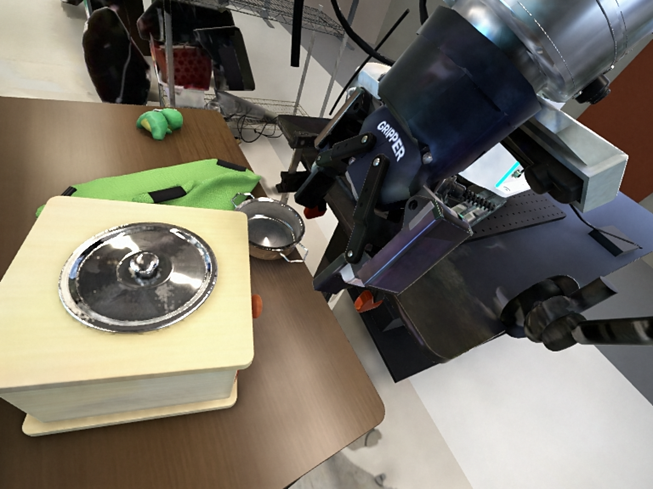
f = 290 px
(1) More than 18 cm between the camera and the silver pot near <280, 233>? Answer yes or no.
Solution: Yes.
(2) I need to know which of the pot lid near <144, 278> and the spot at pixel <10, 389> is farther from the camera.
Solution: pot lid near <144, 278>
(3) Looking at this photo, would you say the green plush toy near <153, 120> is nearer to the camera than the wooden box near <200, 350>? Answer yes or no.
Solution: No.
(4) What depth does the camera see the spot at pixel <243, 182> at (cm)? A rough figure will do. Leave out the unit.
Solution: 44
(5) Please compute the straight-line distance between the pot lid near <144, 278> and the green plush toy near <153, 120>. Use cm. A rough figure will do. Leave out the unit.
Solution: 38
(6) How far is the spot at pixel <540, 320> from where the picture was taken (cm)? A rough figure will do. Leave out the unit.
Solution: 38
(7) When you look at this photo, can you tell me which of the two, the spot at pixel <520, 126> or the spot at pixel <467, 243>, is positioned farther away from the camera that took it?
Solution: spot at pixel <467, 243>
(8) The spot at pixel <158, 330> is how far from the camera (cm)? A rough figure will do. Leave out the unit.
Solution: 19
